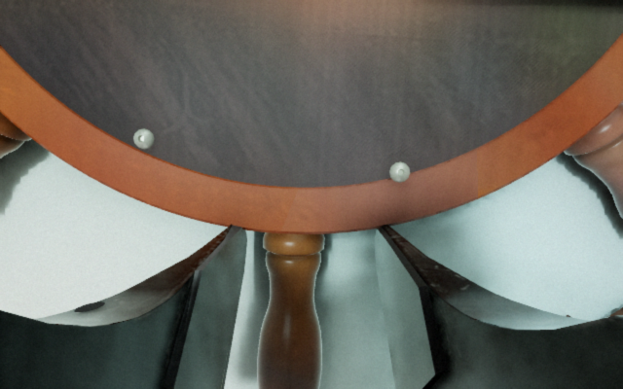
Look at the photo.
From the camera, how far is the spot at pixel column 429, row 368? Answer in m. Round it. 0.08 m
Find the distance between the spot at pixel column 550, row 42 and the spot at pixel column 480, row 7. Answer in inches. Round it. 1 in
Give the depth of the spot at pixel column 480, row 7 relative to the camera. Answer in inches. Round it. 5 in
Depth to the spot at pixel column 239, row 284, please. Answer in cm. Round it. 14 cm
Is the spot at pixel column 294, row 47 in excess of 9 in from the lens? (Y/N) N
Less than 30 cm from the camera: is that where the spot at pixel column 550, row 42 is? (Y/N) Y
